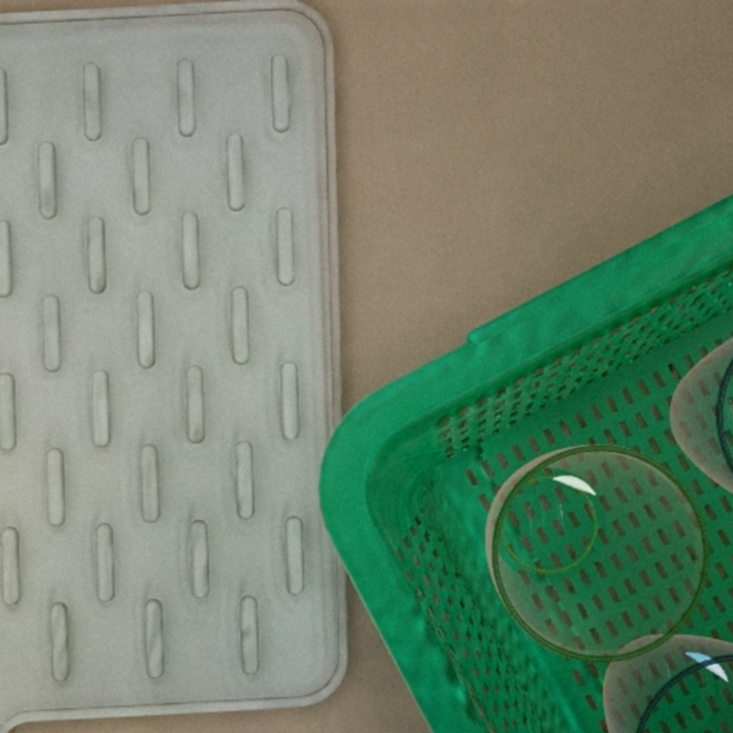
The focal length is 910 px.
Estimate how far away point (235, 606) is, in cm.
39.3
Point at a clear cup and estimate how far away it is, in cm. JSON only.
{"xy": [614, 522], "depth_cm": 37.3}
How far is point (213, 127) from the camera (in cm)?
39.7
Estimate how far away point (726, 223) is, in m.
0.29
